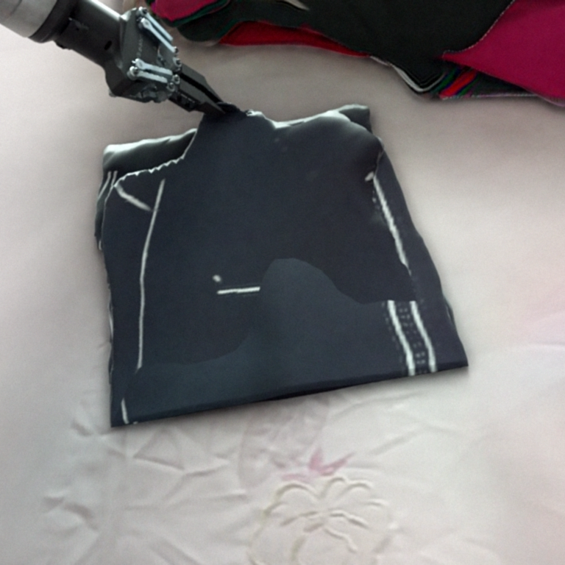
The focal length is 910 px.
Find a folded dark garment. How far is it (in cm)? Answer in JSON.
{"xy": [195, 310], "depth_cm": 78.6}
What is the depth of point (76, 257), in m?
0.85
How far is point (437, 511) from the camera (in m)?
0.66
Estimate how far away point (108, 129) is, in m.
0.95
